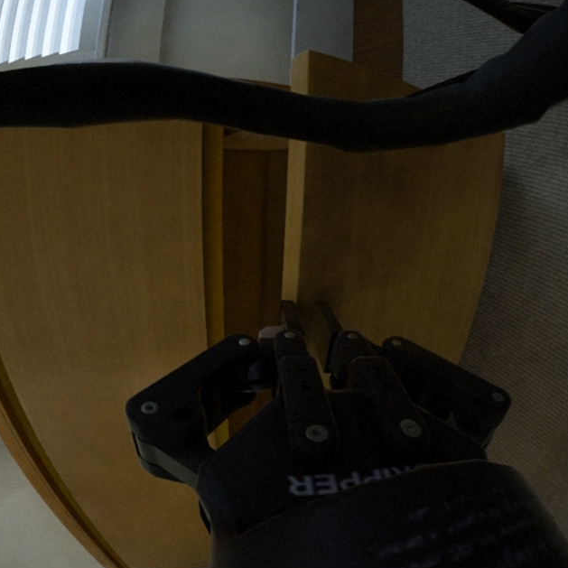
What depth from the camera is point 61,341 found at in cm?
22.9

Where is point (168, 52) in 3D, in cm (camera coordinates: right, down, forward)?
(-26.4, -55.9, 59.0)

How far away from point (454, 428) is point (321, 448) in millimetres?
48

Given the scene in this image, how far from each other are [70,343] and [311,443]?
257mm

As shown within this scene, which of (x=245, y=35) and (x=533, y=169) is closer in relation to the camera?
(x=533, y=169)

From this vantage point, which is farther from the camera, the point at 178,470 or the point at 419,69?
the point at 419,69

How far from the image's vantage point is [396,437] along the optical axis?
71mm

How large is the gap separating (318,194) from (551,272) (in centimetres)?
53.4

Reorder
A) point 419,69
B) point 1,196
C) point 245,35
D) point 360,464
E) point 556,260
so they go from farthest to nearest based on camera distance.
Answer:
point 245,35, point 419,69, point 556,260, point 1,196, point 360,464

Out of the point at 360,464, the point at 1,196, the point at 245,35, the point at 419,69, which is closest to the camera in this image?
the point at 360,464

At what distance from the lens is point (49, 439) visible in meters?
0.25

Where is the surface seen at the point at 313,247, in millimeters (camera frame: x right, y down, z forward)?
(15, -18, 158)

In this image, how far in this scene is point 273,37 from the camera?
2.241 feet

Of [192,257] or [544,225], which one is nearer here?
[192,257]

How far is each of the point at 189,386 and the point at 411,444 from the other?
65 mm

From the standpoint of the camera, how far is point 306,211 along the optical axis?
0.490 ft

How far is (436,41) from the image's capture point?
0.53m

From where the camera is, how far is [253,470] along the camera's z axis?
0.07 meters

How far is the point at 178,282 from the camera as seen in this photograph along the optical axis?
0.27 meters

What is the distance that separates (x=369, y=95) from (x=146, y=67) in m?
0.15

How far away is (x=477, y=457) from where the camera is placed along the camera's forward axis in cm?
6.9

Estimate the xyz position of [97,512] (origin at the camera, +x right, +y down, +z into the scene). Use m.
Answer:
(-0.252, 0.313, 0.304)

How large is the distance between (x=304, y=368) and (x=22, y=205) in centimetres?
24.0
